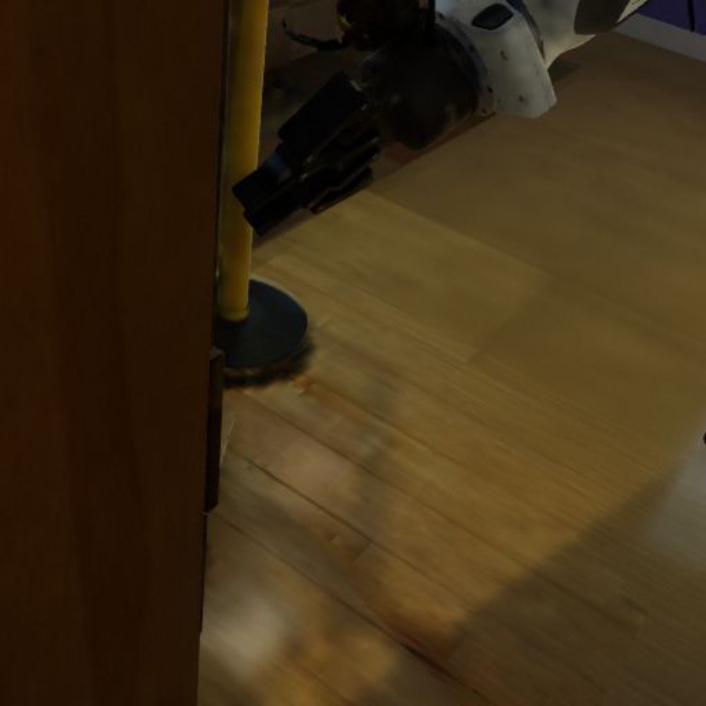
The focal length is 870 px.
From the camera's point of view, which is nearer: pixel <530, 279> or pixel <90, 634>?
Pixel <90, 634>
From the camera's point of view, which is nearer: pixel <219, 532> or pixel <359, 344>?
Pixel <219, 532>
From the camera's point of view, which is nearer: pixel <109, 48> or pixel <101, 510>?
Pixel <109, 48>
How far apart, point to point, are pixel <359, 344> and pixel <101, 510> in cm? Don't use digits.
One hundred forty-one centimetres
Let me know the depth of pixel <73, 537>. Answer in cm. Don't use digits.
Fifty-eight centimetres
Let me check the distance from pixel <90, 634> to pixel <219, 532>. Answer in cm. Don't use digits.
Eighty-six centimetres
